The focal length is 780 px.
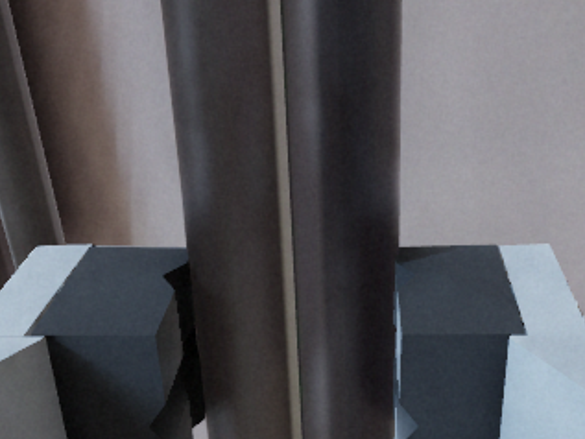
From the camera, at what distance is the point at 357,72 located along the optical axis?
59 millimetres

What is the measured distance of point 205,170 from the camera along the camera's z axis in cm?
6.4

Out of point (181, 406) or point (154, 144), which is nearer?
point (181, 406)

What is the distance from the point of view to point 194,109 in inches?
2.44

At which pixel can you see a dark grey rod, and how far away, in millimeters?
(237, 290), 69 millimeters

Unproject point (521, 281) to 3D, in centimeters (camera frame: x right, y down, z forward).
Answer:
(1.9, 0.5, 6.4)

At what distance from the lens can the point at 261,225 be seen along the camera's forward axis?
6.6 centimetres

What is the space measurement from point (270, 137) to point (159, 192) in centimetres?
9.2

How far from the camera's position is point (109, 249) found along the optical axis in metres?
0.07

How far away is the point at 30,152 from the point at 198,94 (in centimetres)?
8.9

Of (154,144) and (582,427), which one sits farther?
(154,144)

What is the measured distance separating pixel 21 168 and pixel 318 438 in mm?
87

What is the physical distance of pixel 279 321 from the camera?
2.81 inches

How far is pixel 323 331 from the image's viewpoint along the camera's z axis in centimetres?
7.0

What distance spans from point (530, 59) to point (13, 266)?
0.339ft

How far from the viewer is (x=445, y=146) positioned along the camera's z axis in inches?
5.70

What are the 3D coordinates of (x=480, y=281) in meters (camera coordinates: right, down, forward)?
(0.016, 0.005, 0.065)

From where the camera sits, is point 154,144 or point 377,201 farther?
point 154,144
